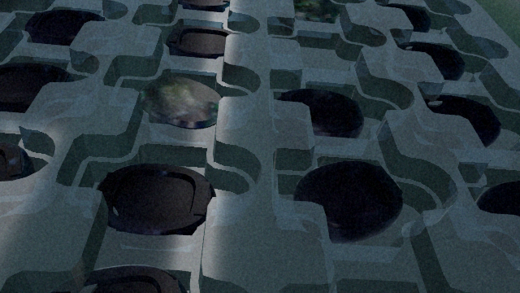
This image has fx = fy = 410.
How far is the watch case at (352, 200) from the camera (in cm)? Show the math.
Real size ≈ 2.5 cm
Edge pixels: (321, 166), (382, 232)
Apparent size = sqrt((382 - 321)^2 + (232 - 166)^2) = 90 px
Distance = focal length * real size / apparent size = 410 * 2.5 / 90 = 11.4 cm
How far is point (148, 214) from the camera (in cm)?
10.4
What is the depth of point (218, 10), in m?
0.192
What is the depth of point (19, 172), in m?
0.106
